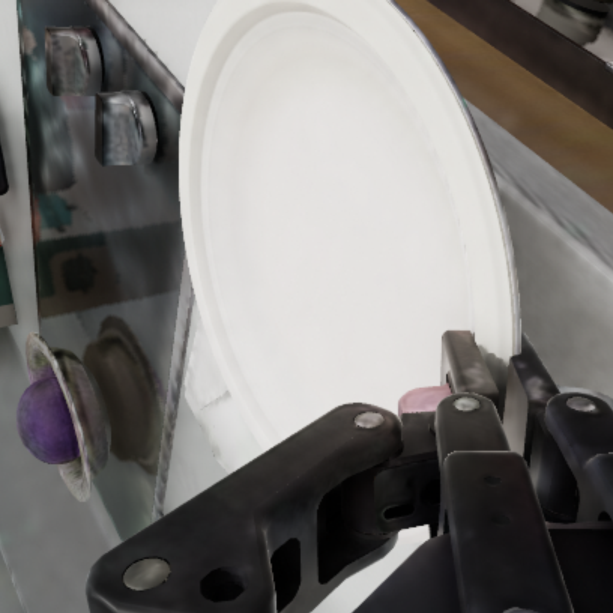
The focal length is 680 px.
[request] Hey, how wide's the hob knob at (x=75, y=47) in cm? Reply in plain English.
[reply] The hob knob at (x=75, y=47) has a width of 3.5 centimetres.
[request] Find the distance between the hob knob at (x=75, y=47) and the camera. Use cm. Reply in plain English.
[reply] Measured from the camera, the hob knob at (x=75, y=47) is 40.3 centimetres away.
